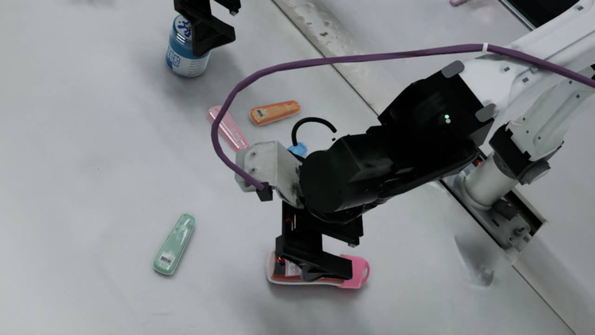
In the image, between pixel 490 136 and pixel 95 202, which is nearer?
pixel 95 202

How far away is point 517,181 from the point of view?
35.71 inches

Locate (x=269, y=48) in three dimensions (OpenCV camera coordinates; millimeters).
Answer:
(-47, -203, 1027)

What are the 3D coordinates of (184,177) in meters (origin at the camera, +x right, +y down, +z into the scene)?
(-0.156, 0.014, 0.827)

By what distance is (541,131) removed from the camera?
777 millimetres

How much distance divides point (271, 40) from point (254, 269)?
17.10 inches

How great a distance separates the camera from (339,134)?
968 millimetres

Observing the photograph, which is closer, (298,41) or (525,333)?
(525,333)

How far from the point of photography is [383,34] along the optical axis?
1145mm

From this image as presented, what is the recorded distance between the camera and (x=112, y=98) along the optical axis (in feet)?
2.826

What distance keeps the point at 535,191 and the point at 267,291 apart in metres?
0.539

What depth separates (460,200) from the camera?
0.980 metres

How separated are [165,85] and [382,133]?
17.98 inches

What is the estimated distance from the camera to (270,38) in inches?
41.01

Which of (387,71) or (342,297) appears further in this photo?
(387,71)

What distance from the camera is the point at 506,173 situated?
0.900m

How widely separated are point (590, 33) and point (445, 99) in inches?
5.79

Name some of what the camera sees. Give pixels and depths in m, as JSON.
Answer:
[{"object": "blue round jar", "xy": [185, 61], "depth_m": 0.900}, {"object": "translucent pink case", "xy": [235, 136], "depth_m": 0.882}, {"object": "translucent green case", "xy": [168, 257], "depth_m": 0.739}, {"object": "translucent orange case", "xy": [275, 115], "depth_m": 0.928}]
